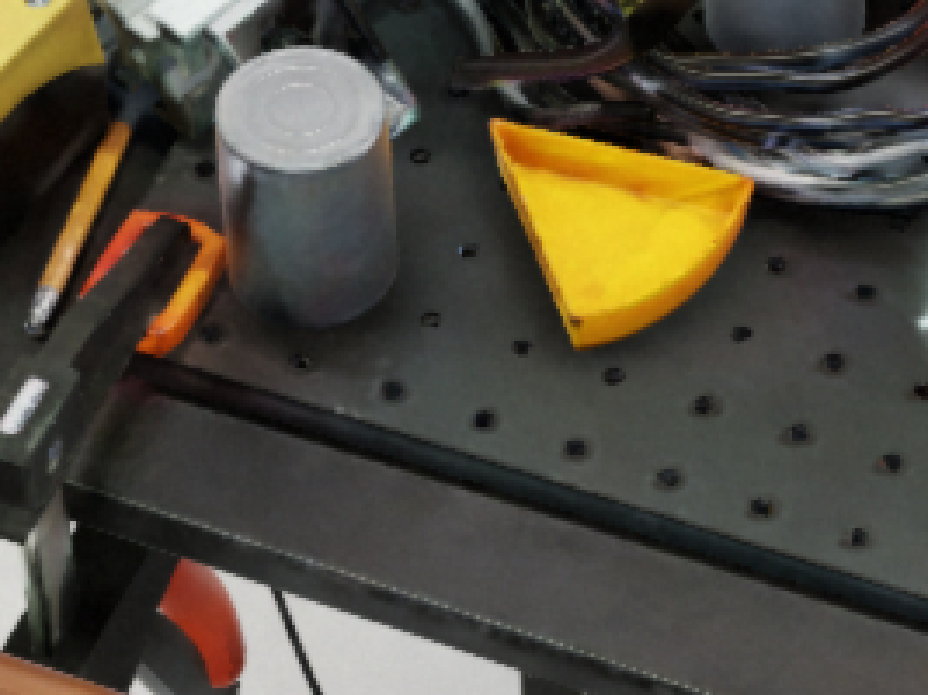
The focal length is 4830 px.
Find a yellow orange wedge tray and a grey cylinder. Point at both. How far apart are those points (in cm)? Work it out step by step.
Yellow orange wedge tray: pixel (606, 283), depth: about 125.2 cm
Grey cylinder: pixel (297, 123), depth: about 120.7 cm
Gap in the image plane: about 8.4 cm
Depth gap = 125.2 - 120.7 = 4.5 cm
Straight-line distance = sqrt(gap in the image plane^2 + depth gap^2) = sqrt(8.4^2 + 4.5^2) = 9.5 cm
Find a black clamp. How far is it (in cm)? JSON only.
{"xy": [22, 456], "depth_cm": 117.2}
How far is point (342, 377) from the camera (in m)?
1.234
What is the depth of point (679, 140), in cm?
127.6
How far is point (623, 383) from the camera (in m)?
1.237
